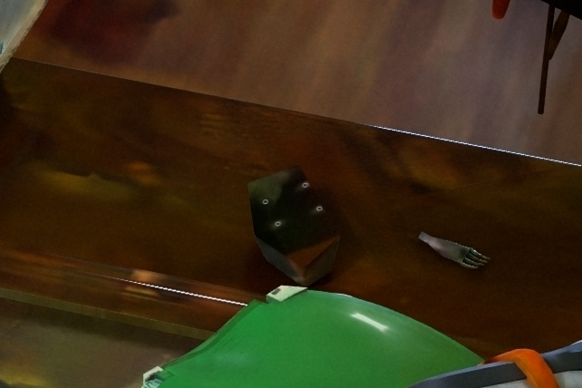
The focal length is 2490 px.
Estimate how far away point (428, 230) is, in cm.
208.5
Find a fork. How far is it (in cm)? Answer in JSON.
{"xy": [453, 249], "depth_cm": 206.1}
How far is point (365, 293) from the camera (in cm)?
201.6
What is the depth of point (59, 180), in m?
2.117
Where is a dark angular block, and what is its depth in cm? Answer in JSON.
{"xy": [305, 238], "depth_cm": 199.3}
